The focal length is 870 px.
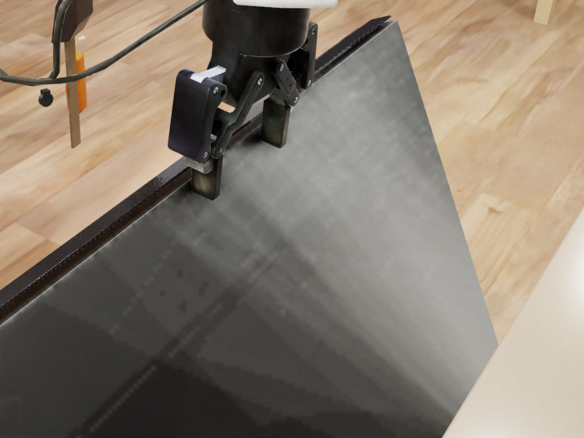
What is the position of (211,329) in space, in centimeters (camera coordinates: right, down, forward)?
(-6.1, 8.5, 66.1)

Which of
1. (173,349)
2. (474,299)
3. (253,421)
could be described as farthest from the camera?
(474,299)

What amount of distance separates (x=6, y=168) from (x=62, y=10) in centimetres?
152.4

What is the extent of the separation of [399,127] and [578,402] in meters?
0.586

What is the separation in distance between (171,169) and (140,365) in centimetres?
15.1

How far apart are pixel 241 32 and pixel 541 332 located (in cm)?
31.2

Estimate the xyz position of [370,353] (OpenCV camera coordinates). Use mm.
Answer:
(75, 128, 828)

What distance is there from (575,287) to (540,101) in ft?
6.693

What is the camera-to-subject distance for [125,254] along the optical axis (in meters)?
0.599

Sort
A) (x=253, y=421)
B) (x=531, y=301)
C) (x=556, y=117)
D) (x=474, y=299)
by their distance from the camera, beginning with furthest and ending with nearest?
(x=556, y=117), (x=474, y=299), (x=253, y=421), (x=531, y=301)

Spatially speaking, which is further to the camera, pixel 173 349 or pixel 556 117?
pixel 556 117

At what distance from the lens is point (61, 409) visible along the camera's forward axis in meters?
0.553

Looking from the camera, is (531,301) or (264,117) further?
(264,117)

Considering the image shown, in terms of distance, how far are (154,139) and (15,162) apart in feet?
1.070

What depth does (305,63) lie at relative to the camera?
681 mm

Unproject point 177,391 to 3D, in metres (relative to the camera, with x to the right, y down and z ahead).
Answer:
(-0.084, 0.126, 0.631)

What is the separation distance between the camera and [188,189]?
0.648 metres

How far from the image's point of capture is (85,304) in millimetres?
571

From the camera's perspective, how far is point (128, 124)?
2.144m

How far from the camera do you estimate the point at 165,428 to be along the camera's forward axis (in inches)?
24.42

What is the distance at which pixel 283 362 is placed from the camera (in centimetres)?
72.7

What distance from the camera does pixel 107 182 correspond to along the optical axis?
6.399 ft
